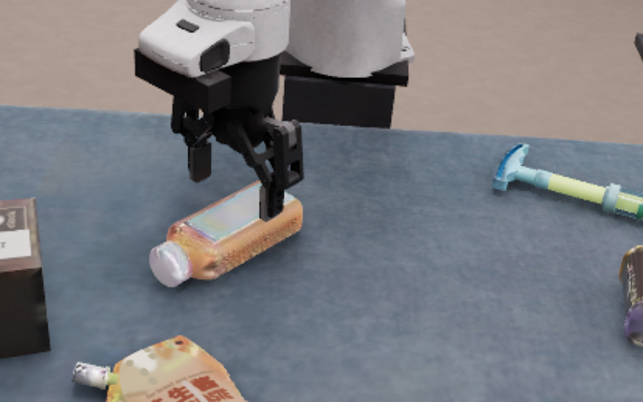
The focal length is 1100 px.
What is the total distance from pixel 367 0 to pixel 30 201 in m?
0.555

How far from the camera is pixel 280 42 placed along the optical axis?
931mm

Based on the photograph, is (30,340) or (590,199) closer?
(30,340)

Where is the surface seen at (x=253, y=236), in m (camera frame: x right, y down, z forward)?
(-0.064, 0.034, 1.037)

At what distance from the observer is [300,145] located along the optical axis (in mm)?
968

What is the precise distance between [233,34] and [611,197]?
1.572 ft

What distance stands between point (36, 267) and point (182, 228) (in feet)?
0.585

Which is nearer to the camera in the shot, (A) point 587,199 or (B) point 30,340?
(B) point 30,340

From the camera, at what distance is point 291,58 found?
140.1cm

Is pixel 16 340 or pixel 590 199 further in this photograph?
pixel 590 199

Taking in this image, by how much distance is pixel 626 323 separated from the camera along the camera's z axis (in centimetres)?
98.1

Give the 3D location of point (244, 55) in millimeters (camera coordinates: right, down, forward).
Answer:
(-63, -120, 911)

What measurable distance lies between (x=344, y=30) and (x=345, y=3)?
3.4 centimetres

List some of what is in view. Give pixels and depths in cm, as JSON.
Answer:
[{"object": "light green tube", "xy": [598, 194], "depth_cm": 117.0}, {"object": "orange bottle", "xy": [216, 239], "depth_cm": 100.9}, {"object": "orange spout pouch", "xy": [179, 399], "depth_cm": 86.4}]

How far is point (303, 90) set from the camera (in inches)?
54.81

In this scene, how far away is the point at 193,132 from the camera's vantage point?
1028 mm

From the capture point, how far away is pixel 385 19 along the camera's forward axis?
137.3cm

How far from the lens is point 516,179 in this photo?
120.2cm
